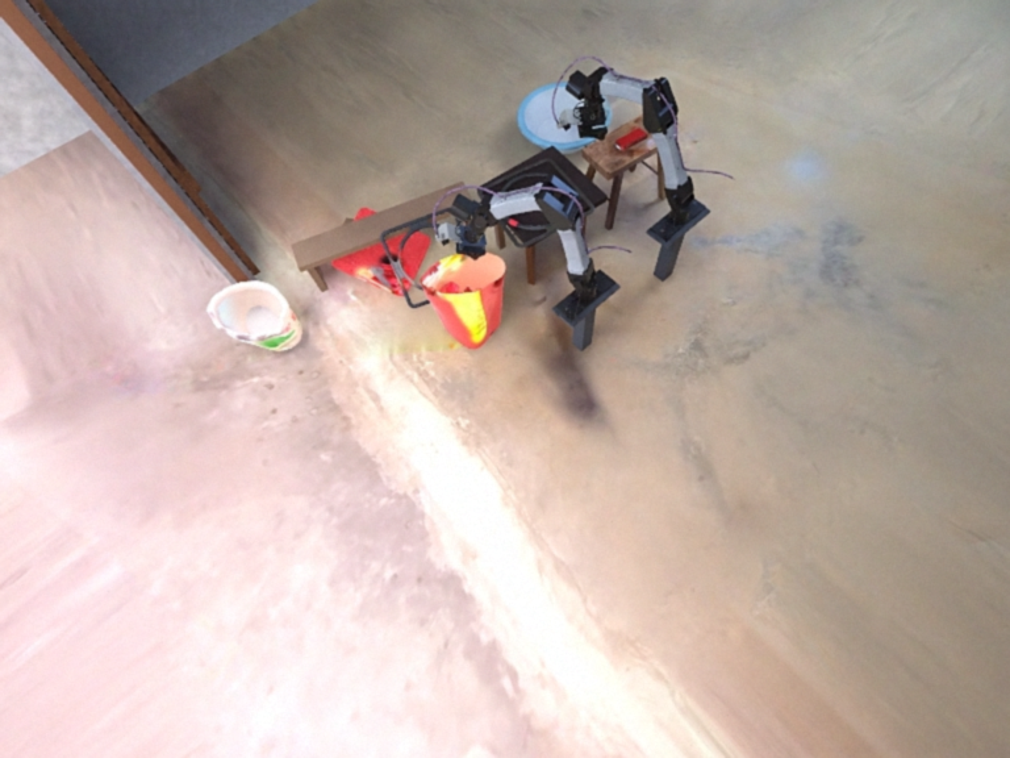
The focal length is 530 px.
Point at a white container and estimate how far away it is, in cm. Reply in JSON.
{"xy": [246, 321], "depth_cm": 221.8}
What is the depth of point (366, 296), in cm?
223.7
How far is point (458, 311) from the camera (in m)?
1.91
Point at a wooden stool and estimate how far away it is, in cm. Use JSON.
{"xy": [601, 158], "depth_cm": 205.4}
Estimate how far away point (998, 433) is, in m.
1.79
